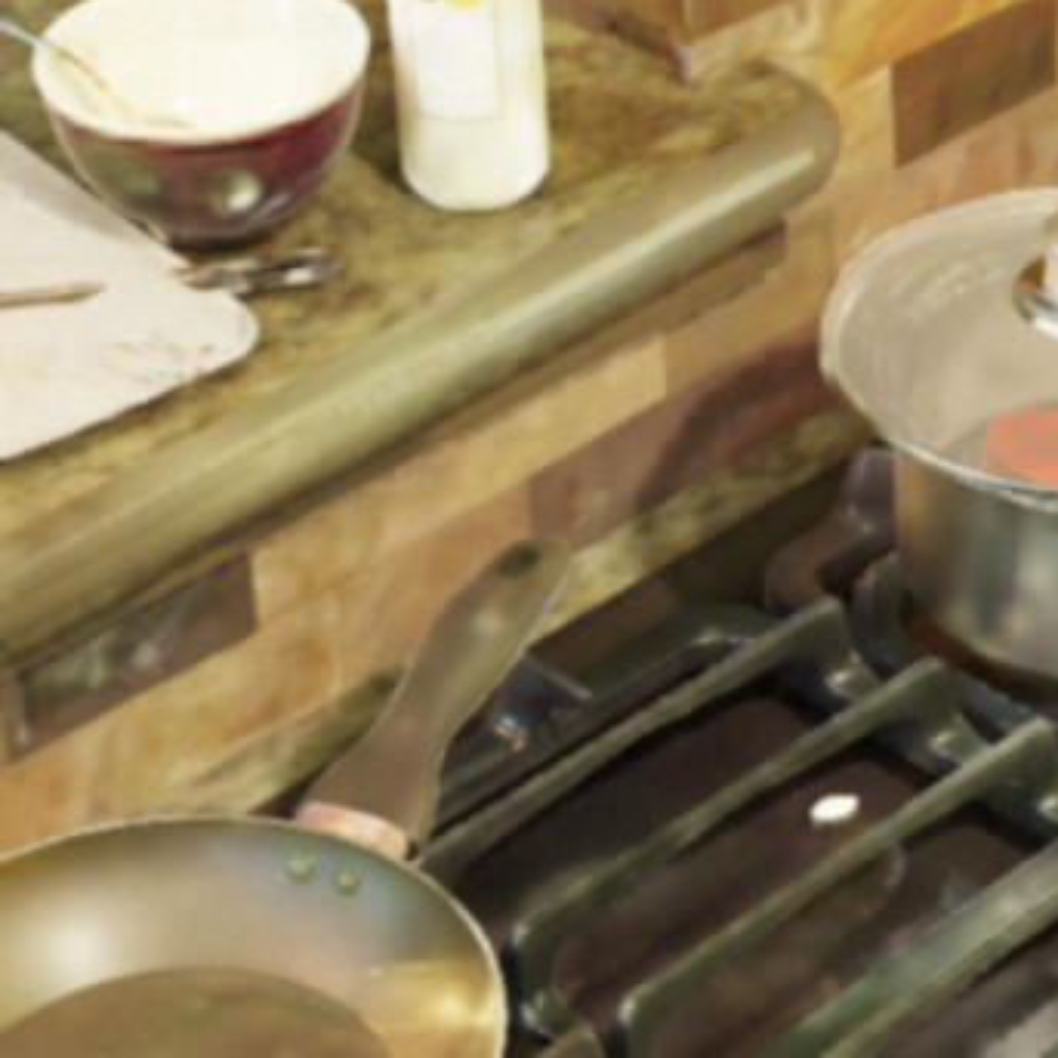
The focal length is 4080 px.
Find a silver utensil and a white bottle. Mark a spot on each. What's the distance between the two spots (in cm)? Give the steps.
Silver utensil: at (217, 276), depth ≈ 139.0 cm
White bottle: at (482, 78), depth ≈ 140.8 cm
Offset across the image ≈ 11.2 cm
Depth offset = 140.8 - 139.0 = 1.8 cm
Straight-line distance = √(offset across the image² + depth offset²) = √(11.2² + 1.8²) = 11.3 cm
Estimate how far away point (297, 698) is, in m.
1.478
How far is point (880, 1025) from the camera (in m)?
1.264
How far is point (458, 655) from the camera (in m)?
1.320
